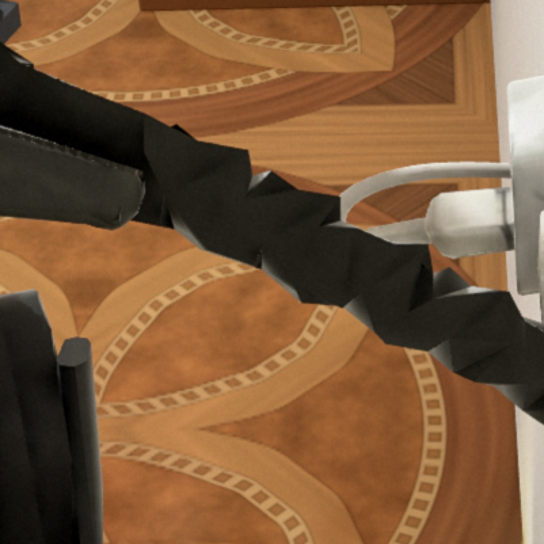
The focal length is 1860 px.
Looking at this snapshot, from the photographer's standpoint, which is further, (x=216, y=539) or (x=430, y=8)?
(x=430, y=8)

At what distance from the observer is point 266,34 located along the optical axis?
219.4 centimetres

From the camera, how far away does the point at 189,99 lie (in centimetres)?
209.7

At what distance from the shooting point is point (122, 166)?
0.161 metres

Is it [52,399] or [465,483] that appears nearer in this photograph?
[52,399]

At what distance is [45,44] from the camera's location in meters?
2.208

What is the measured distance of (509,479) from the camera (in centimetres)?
160.8

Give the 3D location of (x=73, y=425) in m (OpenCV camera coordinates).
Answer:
(-0.026, 0.020, 0.242)

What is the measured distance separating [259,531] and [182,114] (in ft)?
2.103

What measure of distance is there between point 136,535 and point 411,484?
0.791 feet

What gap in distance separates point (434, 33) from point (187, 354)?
609 mm

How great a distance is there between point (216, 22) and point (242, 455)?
0.736 m

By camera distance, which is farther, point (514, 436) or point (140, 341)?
point (140, 341)

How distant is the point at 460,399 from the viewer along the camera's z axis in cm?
168.9

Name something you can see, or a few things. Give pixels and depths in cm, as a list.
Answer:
- thin cord [384, 179]: 40.9 cm

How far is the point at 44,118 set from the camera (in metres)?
0.162

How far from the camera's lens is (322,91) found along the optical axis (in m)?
2.093

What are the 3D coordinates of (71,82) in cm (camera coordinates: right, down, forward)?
(-23.1, -21.8, 214.0)
